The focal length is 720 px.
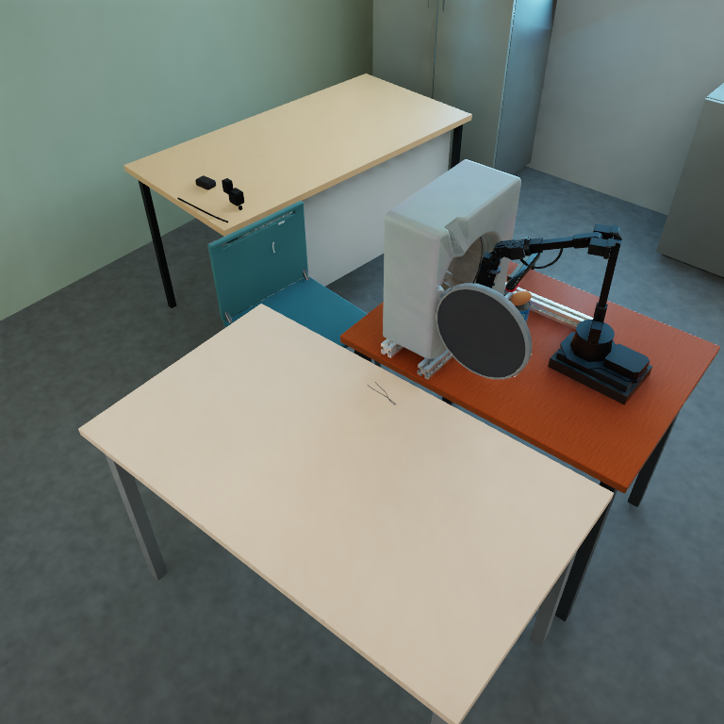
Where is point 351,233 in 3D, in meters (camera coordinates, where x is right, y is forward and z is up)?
(-0.048, 3.204, 0.574)

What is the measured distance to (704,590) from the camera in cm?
234.7

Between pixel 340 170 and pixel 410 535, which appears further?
pixel 340 170

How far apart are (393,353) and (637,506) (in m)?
1.170

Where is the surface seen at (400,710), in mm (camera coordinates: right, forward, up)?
(110, 2076, -1007)

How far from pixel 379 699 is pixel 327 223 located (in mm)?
1856

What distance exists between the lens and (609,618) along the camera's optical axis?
7.471 ft

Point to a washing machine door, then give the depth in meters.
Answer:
(465,313), 1.821 meters

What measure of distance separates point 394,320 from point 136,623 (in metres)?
1.273

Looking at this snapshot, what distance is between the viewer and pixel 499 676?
84.48 inches

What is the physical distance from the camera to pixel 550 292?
230.8 centimetres

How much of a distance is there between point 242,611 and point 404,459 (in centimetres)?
88.4

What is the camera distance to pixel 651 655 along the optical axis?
2.189 m

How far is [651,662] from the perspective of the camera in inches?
85.58

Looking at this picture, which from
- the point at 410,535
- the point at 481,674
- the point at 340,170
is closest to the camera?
the point at 481,674

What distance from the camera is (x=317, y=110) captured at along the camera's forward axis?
3.345 m

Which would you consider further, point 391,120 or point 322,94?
point 322,94

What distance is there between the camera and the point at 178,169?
9.635ft
